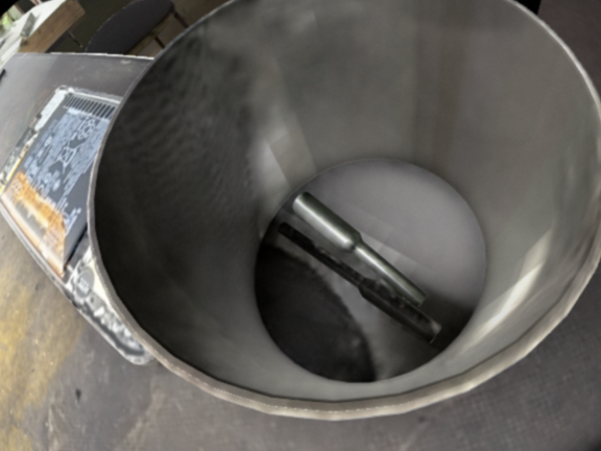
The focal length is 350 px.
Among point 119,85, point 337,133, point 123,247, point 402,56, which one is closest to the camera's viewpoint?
point 123,247

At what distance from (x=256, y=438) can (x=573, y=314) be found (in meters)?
0.08

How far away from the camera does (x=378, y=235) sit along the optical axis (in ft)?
0.26

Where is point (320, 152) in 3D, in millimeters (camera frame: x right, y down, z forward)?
(5, -17, 83)

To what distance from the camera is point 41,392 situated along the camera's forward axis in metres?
0.09

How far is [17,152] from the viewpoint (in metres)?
0.14

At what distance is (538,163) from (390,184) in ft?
0.15

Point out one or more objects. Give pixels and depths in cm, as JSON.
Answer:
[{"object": "gray metal cup", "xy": [460, 72], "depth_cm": 5.1}]

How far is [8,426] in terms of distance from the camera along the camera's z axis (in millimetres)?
90

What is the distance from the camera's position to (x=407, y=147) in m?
0.08

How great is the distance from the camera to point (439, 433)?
0.06m

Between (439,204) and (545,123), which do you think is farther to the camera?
(439,204)

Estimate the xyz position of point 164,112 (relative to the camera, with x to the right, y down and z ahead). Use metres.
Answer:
(-0.020, -0.016, 0.047)

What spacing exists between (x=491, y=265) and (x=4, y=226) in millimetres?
203

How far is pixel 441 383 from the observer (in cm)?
1.9

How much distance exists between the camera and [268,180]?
0.08m

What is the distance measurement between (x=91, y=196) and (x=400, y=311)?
60 millimetres

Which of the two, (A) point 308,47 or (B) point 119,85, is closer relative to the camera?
(A) point 308,47
